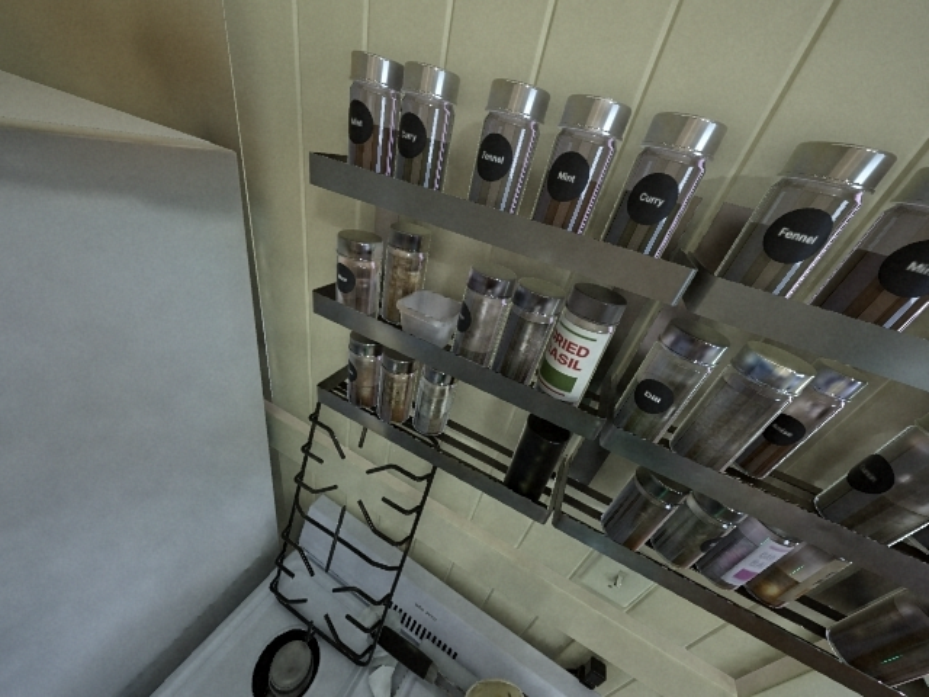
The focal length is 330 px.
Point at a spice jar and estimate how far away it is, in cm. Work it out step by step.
Pixel: (516, 119)
Opposite edges: (479, 137), (535, 152)
Size in pixels = sqrt((535 - 479)**2 + (152 - 137)**2) = 58 px
True size ~ 4.2 cm
Distance from the camera = focal length * true size / size in pixels = 330 * 4.2 / 58 = 23.9 cm
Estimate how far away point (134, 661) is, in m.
0.495
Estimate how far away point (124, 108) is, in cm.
47.2
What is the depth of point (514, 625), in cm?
60.7
